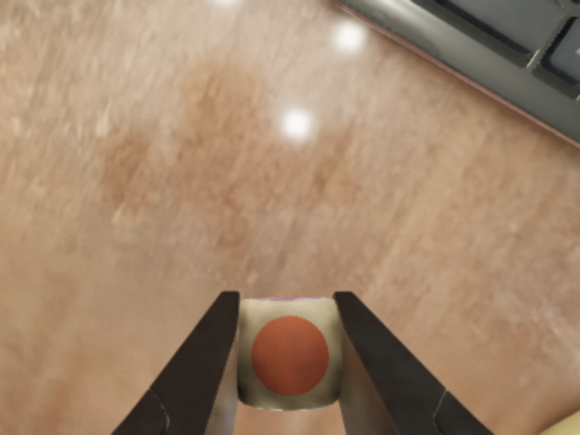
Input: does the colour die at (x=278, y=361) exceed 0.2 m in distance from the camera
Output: nope
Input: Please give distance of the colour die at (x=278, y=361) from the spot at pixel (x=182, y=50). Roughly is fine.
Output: 0.13 m
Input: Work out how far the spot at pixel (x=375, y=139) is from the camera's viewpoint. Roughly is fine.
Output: 0.20 m
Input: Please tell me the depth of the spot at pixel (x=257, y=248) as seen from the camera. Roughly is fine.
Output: 0.21 m
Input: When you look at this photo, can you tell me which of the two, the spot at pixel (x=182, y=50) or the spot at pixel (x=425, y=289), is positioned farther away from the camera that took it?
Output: the spot at pixel (x=425, y=289)
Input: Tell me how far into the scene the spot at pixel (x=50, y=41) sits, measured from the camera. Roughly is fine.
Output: 0.18 m
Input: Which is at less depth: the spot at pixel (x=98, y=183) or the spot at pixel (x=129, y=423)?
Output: the spot at pixel (x=129, y=423)
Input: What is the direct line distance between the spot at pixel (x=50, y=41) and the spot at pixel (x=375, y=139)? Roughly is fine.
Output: 0.13 m
